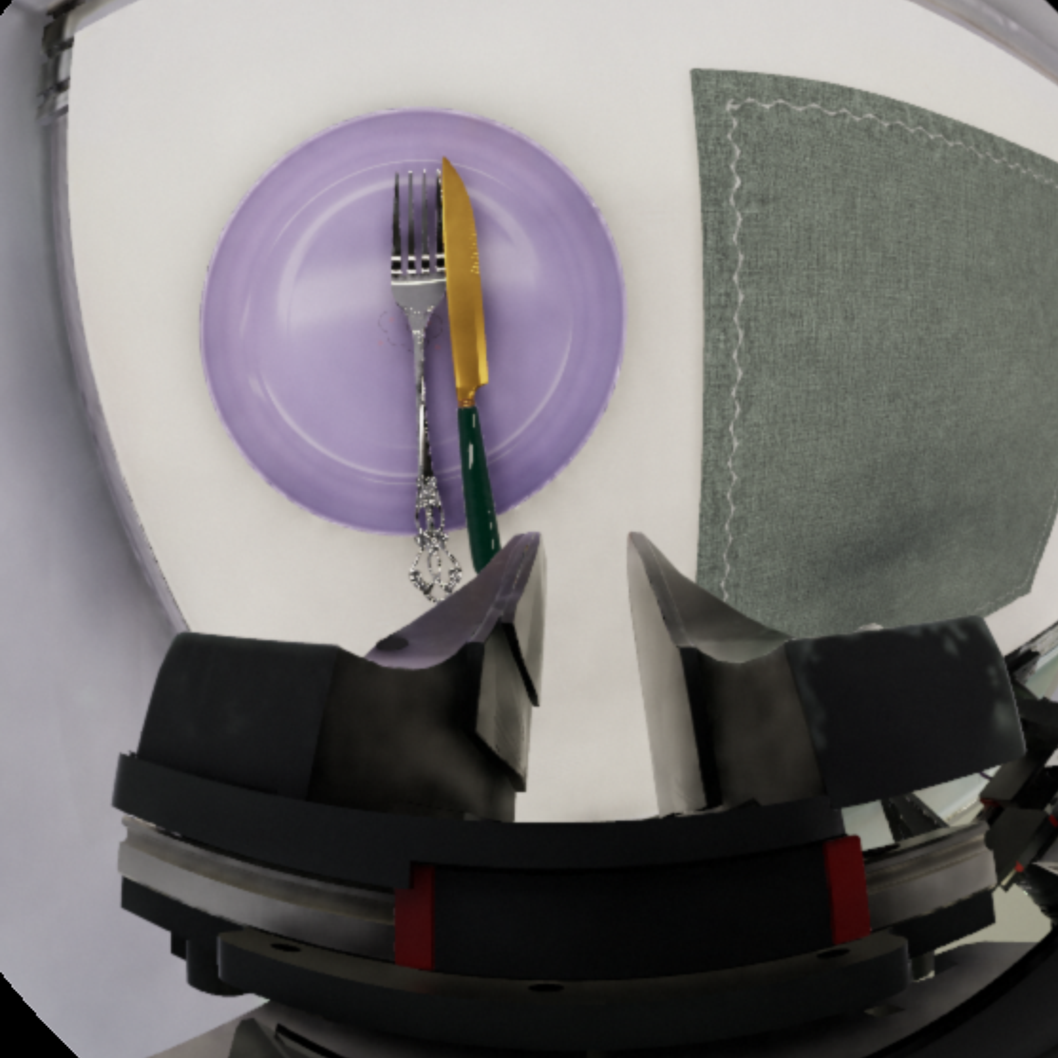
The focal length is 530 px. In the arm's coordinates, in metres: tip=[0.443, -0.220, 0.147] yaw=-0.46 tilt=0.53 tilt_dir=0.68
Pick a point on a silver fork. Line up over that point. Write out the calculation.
Silver fork: pixel (430, 291)
Where the gripper would land: (519, 408)
Error right in the image ≈ -0.039 m
Error up in the image ≈ 0.062 m
Image right, in the arm's axes = (cos(yaw), sin(yaw)) = (cos(-0.46), sin(-0.46)) = (0.896, -0.444)
Image up, in the arm's axes = (-sin(yaw), cos(yaw)) = (0.444, 0.896)
Move = error right × image right + error up × image up = -0.039 × (0.896, -0.444) + 0.062 × (0.444, 0.896) = (-0.007, 0.073) m
New position = tip + move = (0.443, -0.220) + (-0.007, 0.073) = (0.436, -0.147) m
Length of the move = √((-0.007)² + 0.073²) = 0.073 m
Already lined up (within 0.02 m)? 0.073 ≥ 0.02, so no
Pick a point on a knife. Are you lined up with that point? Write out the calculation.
Knife: pixel (464, 247)
Where the gripper would land: (519, 408)
Error right in the image ≈ -0.021 m
Error up in the image ≈ 0.081 m
Image right, in the arm's axes = (cos(yaw), sin(yaw)) = (cos(-0.46), sin(-0.46)) = (0.896, -0.444)
Image up, in the arm's axes = (-sin(yaw), cos(yaw)) = (0.444, 0.896)
Move = error right × image right + error up × image up = -0.021 × (0.896, -0.444) + 0.081 × (0.444, 0.896) = (0.017, 0.082) m
New position = tip + move = (0.443, -0.220) + (0.017, 0.082) = (0.460, -0.138) m
Length of the move = √(0.017² + 0.082²) = 0.084 m
Lined up (within 0.02 m)? 0.084 ≥ 0.02, so no
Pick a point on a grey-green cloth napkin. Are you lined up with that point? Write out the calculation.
Grey-green cloth napkin: pixel (905, 496)
Where the gripper would land: (519, 408)
Error right in the image ≈ 0.288 m
Error up in the image ≈ -0.096 m
Image right, in the arm's axes = (cos(yaw), sin(yaw)) = (cos(-0.46), sin(-0.46)) = (0.896, -0.444)
Image up, in the arm's axes = (-sin(yaw), cos(yaw)) = (0.444, 0.896)
Move = error right × image right + error up × image up = 0.288 × (0.896, -0.444) + (-0.096) × (0.444, 0.896) = (0.215, -0.214) m
New position = tip + move = (0.443, -0.220) + (0.215, -0.214) = (0.658, -0.434) m
Length of the move = √(0.215² + (-0.214)²) = 0.303 m
Lined up (within 0.02 m)? 0.303 ≥ 0.02, so no
